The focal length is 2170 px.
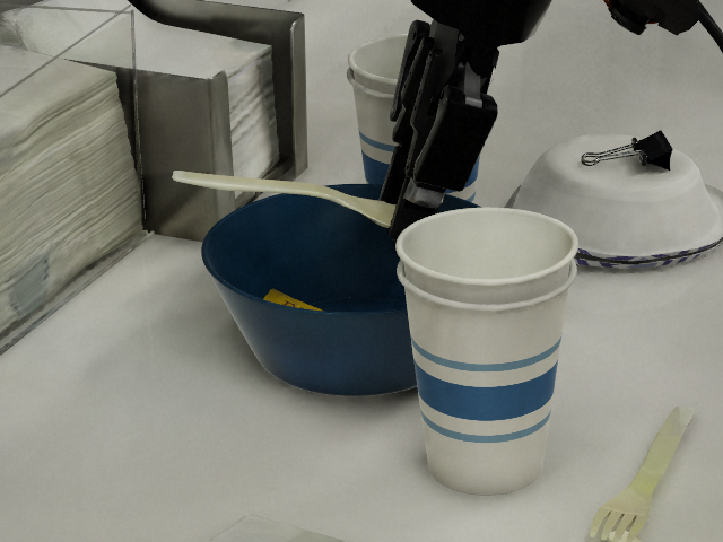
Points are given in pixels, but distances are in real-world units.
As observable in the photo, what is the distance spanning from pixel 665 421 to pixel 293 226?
0.262 meters

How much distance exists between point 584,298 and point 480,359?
0.259m

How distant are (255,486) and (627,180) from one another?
36.9cm

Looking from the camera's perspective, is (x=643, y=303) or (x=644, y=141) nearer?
(x=643, y=303)

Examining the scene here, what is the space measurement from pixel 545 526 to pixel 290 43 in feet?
1.550

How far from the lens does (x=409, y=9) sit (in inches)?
70.52

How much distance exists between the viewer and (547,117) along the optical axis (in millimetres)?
1565

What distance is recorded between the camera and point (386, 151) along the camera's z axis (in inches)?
51.75

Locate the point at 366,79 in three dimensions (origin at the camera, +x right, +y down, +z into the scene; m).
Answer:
(0.003, -0.115, 1.302)

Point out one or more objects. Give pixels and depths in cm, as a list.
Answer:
- plastic spoon (374, 212): 120.7 cm
- paper cup (521, 255): 110.7 cm
- plastic fork (672, 434): 113.8 cm
- black binder clip (649, 151): 136.8 cm

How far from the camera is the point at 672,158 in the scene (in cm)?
138.4

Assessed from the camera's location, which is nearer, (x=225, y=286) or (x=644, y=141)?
(x=225, y=286)

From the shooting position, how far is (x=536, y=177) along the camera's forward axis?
1.376m

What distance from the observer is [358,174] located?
1.476 metres

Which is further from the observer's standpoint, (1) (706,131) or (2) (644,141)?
(1) (706,131)

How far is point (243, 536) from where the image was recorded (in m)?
1.057

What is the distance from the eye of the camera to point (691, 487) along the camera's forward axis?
3.609ft

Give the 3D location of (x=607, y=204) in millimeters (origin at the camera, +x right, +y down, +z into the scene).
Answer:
(152, -41, 1338)
